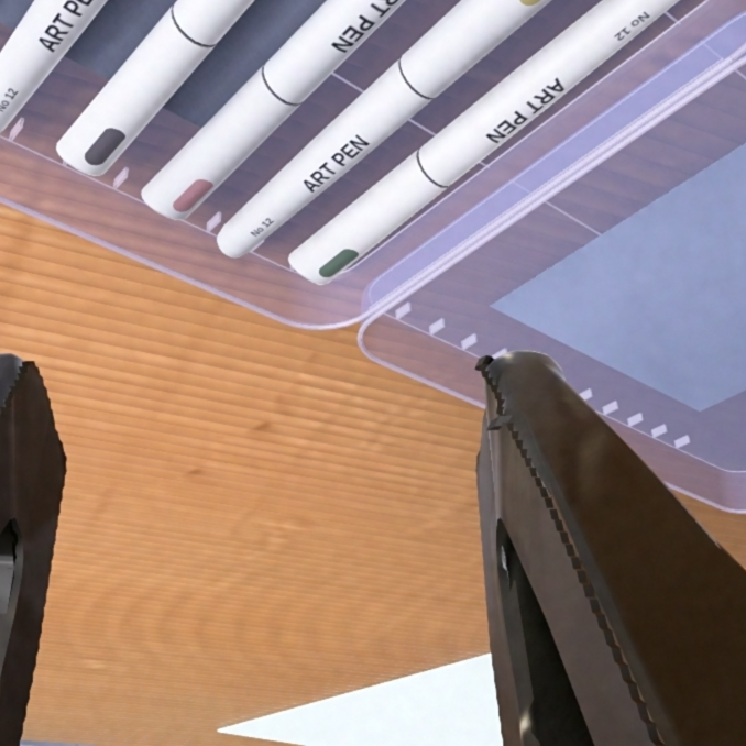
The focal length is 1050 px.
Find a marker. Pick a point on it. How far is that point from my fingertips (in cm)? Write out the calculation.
Where the fingertips would meet: at (267, 401), depth ≈ 8.9 cm
Marker: at (396, 94), depth ≈ 23.4 cm
Forward = object depth - fingertip depth = 23.4 - 8.9 = 14.5 cm
Right of the fingertips ≈ 1.9 cm
Down from the fingertips ≈ -5.8 cm
Total distance = √(forward² + right² + down²) = √(14.5² + 1.9² + (-5.8)²) = 15.7 cm
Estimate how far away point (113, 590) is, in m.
0.521
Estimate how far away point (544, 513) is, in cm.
6.3
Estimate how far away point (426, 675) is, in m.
0.648
